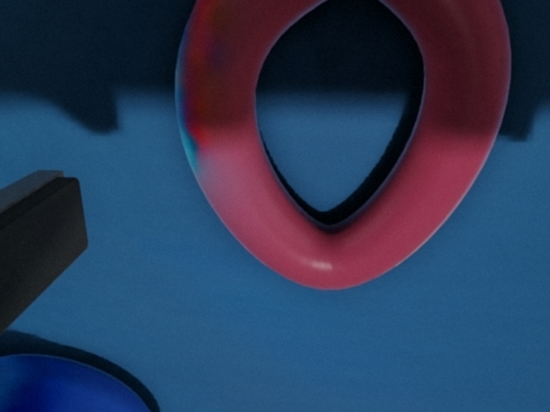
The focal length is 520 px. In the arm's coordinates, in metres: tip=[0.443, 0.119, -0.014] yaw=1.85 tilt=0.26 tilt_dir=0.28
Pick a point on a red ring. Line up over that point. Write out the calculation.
Red ring: at (462, 46)
Spot straight below the gripper: (342, 108)
Offset right in the picture ≈ 0.019 m
Offset up in the picture ≈ 0.020 m
Picture right, in the arm's axes = (cos(yaw), sin(yaw)) = (cos(1.85), sin(1.85)) = (-0.276, 0.961)
Picture up, in the arm's axes = (-sin(yaw), cos(yaw)) = (-0.961, -0.276)
Move = offset right × picture right + offset up × picture up = 0.019 × (-0.276, 0.961) + 0.020 × (-0.961, -0.276) = (-0.024, 0.013) m
New position = tip + move = (0.443, 0.119) + (-0.024, 0.013) = (0.419, 0.132) m
Distance to move = √((-0.024)² + 0.013²) = 0.027 m
Lined up before the move (within 0.02 m)? 0.027 ≥ 0.02, so no
